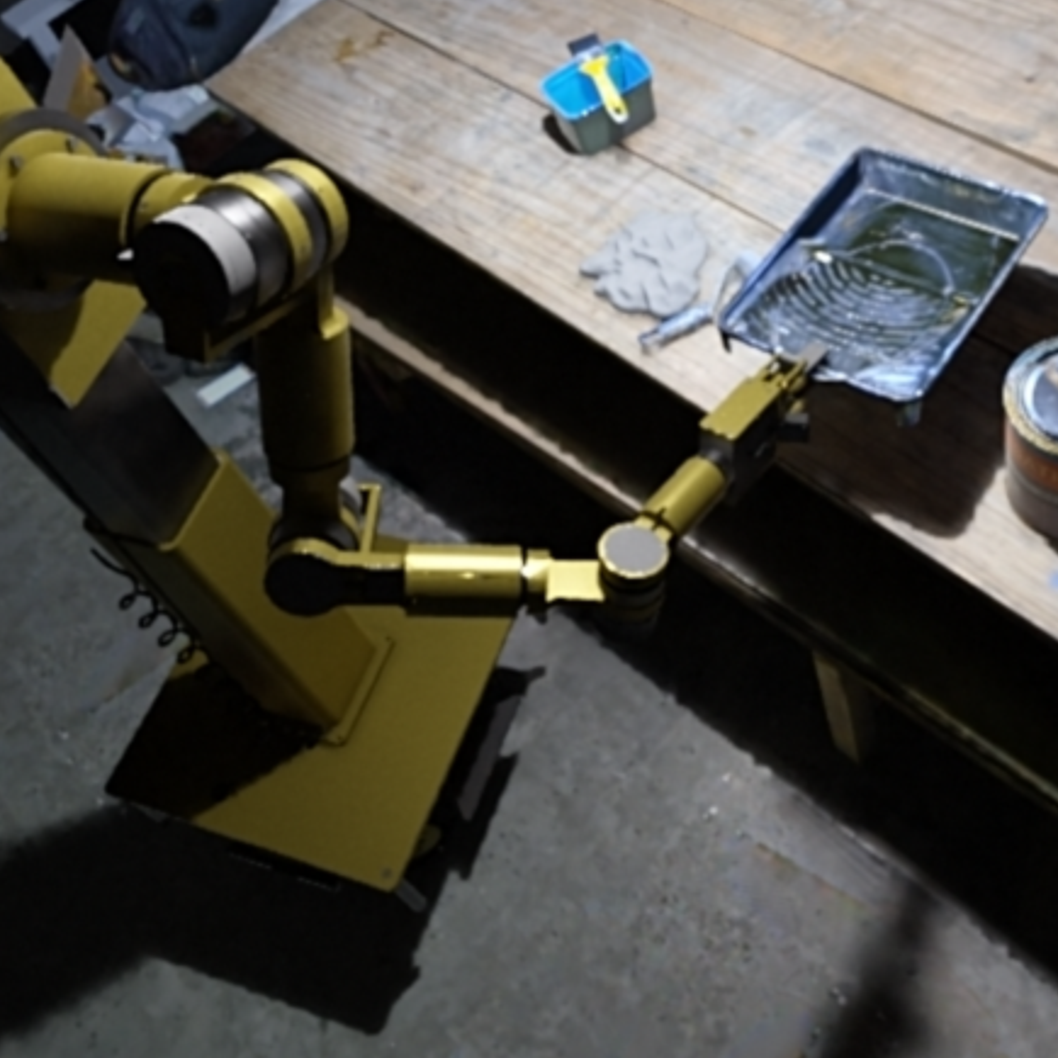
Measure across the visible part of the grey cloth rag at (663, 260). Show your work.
Physical span: about 15.8 cm
Edges: (608, 302), (700, 233)
Span in pixels = sqrt((700 - 608)^2 + (302 - 233)^2) = 115 px
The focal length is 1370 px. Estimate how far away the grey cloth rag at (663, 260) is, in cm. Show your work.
Depth = focal length * physical span / span in pixels = 1370 * 15.8 / 115 = 188.2 cm
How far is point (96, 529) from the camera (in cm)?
162.9
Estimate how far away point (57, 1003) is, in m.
2.131
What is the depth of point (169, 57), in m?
2.497
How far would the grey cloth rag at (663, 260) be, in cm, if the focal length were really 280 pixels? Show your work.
Depth = focal length * physical span / span in pixels = 280 * 15.8 / 115 = 38.5 cm
